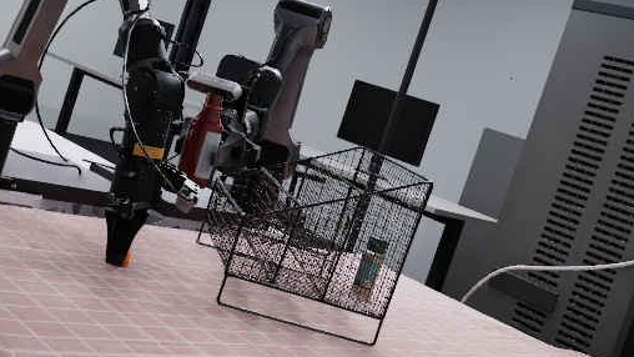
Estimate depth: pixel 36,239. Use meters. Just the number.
1.20
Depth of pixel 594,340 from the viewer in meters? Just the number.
1.81
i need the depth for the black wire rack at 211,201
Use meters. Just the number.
1.51
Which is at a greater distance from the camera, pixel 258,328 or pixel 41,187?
pixel 41,187
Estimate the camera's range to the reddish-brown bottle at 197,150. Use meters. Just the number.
1.31
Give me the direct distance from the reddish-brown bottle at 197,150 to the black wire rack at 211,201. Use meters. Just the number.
0.22
